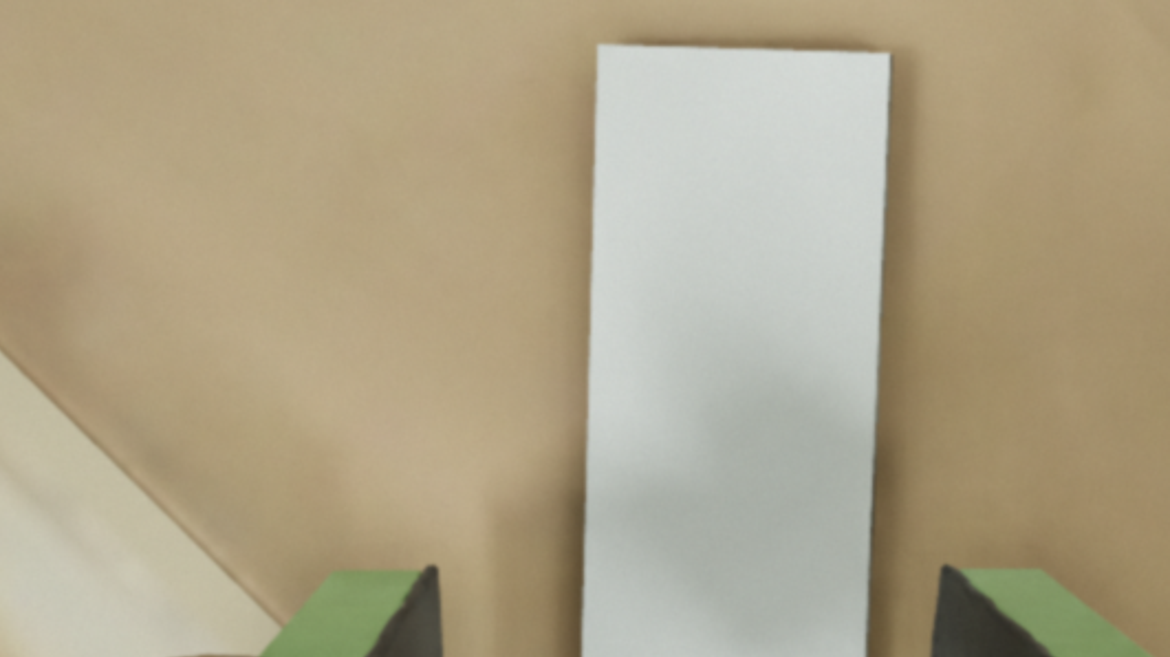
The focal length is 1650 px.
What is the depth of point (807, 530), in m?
0.14
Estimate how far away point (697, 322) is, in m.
0.14
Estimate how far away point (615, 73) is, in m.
0.14
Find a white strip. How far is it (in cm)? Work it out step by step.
Pixel: (781, 534)
Edge pixels: (586, 498), (874, 506)
Size in pixels = √((874 - 586)² + (506 - 498)²) = 288 px
Physical size ≈ 2.5 cm
Distance = focal length · physical size / size in pixels = 1650 · 2.5 / 288 = 14.3 cm
